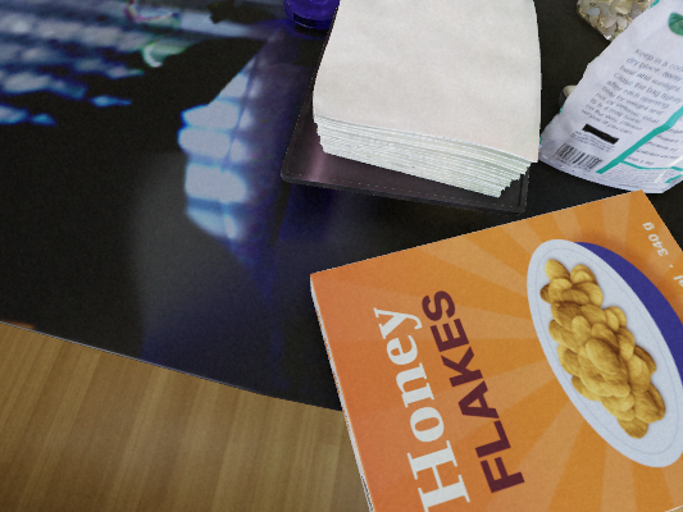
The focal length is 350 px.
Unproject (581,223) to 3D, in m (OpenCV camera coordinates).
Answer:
(0.188, -0.026, 0.288)

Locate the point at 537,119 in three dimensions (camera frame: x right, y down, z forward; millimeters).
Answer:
(149, -104, 277)

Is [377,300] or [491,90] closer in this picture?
[377,300]

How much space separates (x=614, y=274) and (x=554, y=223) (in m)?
0.055

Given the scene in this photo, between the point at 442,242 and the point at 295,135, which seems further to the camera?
the point at 295,135

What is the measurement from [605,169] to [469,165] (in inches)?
6.34

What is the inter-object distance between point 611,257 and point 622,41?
0.513 feet

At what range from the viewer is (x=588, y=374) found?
250mm

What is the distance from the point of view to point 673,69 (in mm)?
264

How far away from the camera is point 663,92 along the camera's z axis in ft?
0.904

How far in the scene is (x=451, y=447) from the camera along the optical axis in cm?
22.8

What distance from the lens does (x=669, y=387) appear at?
25.1cm

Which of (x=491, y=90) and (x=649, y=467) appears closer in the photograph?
(x=649, y=467)

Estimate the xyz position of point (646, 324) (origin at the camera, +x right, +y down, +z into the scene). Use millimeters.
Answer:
(217, 49, 264)

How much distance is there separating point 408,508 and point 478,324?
0.125 meters

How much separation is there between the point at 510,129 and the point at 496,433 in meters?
0.215

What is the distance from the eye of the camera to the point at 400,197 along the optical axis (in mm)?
308

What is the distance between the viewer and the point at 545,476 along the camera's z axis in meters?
0.227

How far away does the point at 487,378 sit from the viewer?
24.4 centimetres

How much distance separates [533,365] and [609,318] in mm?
69

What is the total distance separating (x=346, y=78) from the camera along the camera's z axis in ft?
0.938
